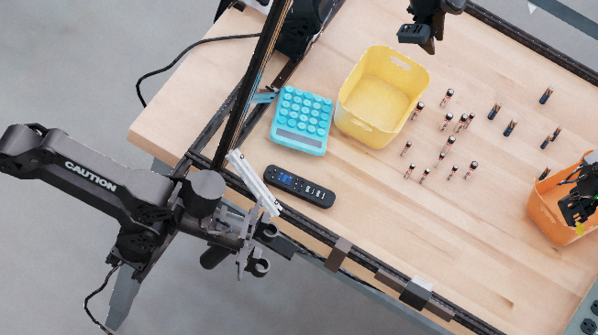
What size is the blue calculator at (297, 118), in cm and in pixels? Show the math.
Physical span ≈ 11.1 cm
Edge pixels: (274, 113), (329, 127)
Apparent span = sqrt((329 - 274)^2 + (127 - 113)^2) = 57 px
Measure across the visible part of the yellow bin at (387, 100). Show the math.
Physical span ≈ 14.8 cm
Edge pixels: (347, 76), (409, 114)
Apparent span = sqrt((409 - 347)^2 + (114 - 76)^2) = 73 px
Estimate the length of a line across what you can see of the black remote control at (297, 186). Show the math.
Physical span ≈ 14.3 cm
Edge pixels: (264, 171), (333, 202)
Apparent span = sqrt((333 - 264)^2 + (202 - 171)^2) = 76 px
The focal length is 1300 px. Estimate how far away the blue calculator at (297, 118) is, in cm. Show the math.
Distance = focal length * physical span / apparent span = 1300 * 11.1 / 57 = 253.2 cm
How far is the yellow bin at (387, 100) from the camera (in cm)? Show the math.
Distance = focal length * physical span / apparent span = 1300 * 14.8 / 73 = 263.6 cm
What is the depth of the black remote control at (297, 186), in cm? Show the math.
Distance = focal length * physical span / apparent span = 1300 * 14.3 / 76 = 244.6 cm
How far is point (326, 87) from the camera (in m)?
2.610
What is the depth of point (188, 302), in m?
3.235
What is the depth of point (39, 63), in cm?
354.1
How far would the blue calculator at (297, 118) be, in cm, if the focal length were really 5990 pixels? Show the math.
Distance = focal length * physical span / apparent span = 5990 * 11.1 / 57 = 1166.5 cm
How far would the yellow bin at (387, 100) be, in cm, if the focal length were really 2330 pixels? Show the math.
Distance = focal length * physical span / apparent span = 2330 * 14.8 / 73 = 472.4 cm
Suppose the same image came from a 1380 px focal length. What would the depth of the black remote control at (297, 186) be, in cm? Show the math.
Distance = focal length * physical span / apparent span = 1380 * 14.3 / 76 = 259.7 cm
